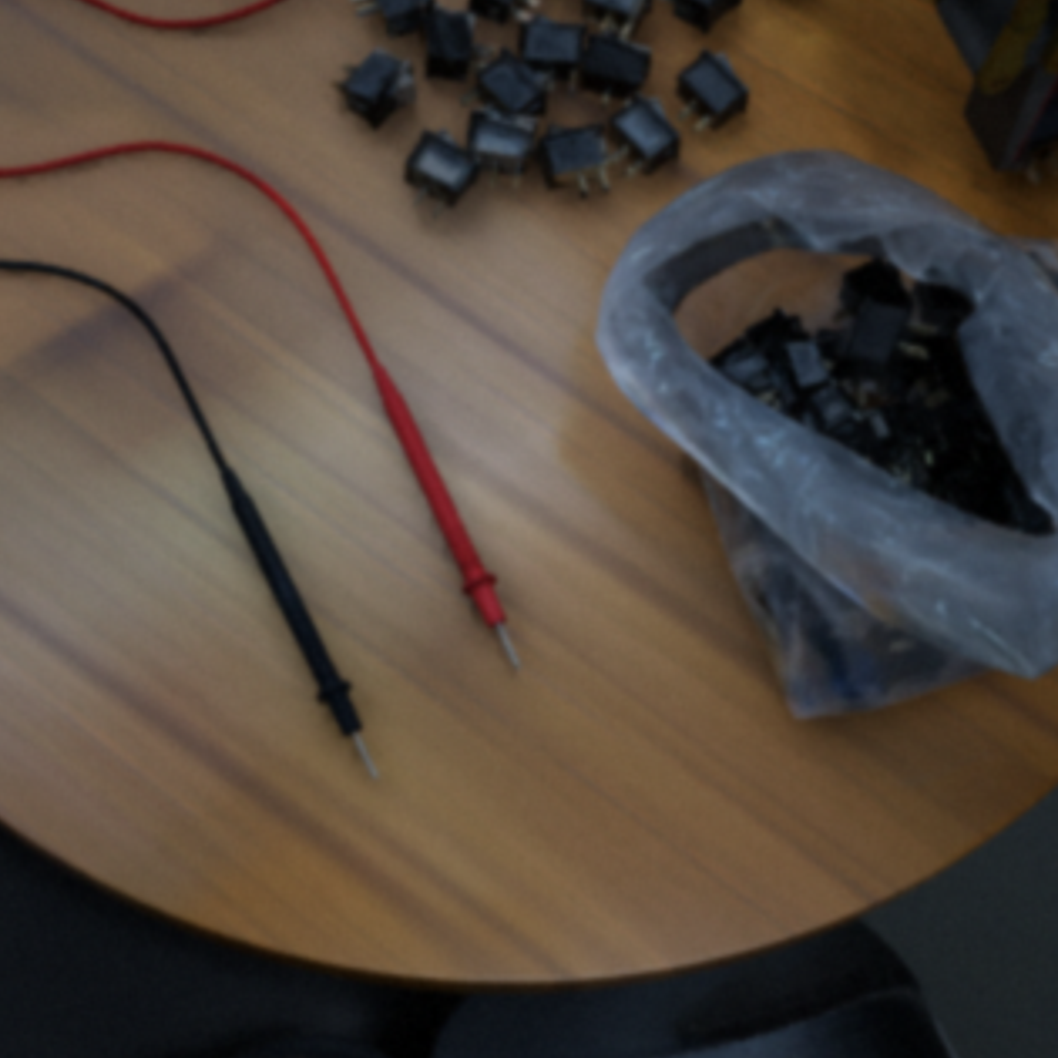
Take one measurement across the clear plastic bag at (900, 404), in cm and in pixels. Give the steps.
Real size ≈ 16.0 cm
Endpoints: (767, 154), (1044, 674)
Size in the image = √((1044 - 767)² + (674 - 154)²) = 589 px
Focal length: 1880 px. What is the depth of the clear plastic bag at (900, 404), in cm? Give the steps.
Depth = focal length × real size / size in the image = 1880 × 16.0 / 589 = 51.1 cm
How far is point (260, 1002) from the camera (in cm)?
63.0
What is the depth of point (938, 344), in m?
0.536
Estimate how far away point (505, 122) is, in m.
0.581
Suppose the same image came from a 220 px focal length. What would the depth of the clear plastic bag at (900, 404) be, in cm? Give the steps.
Depth = focal length × real size / size in the image = 220 × 16.0 / 589 = 6.0 cm
